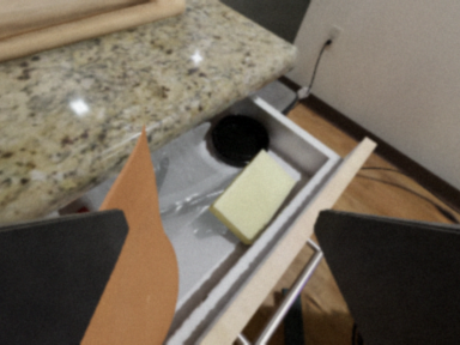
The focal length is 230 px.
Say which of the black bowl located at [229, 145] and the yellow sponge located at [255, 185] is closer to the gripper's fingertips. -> The yellow sponge.
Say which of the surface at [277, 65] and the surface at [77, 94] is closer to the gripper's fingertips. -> The surface at [77, 94].
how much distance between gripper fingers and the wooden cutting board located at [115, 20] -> 310 mm.
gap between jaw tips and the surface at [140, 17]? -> 325 mm.
